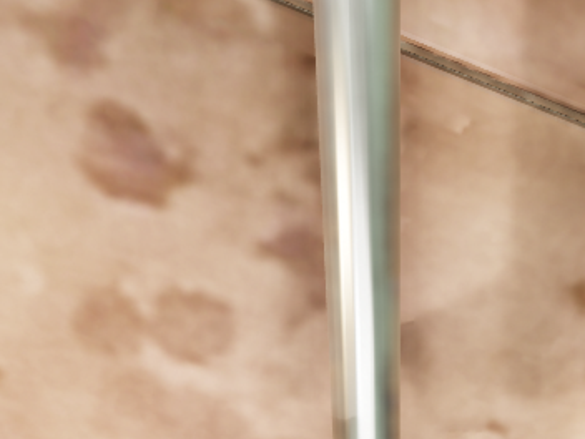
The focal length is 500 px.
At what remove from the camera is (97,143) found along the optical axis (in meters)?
0.08

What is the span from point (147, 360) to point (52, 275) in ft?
0.07

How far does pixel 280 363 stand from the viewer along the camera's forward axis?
83 millimetres

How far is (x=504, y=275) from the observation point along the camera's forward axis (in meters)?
0.07

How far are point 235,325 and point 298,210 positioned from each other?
22mm

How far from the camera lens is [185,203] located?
7.8cm

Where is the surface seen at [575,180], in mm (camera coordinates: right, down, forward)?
(41, -6, 66)

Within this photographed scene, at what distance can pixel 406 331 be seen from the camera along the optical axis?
0.08 meters

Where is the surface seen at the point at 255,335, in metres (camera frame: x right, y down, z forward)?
(-0.005, 0.019, 0.083)

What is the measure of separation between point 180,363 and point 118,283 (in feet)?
0.05

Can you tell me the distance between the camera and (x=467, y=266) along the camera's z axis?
0.07 m

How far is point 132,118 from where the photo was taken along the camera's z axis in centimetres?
7.5

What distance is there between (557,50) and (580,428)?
0.06 m

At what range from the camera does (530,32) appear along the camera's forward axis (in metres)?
0.06

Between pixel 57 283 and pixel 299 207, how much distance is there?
0.04m

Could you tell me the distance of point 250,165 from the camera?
2.92 inches

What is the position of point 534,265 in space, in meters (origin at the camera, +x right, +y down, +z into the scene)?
(0.037, 0.007, 0.071)
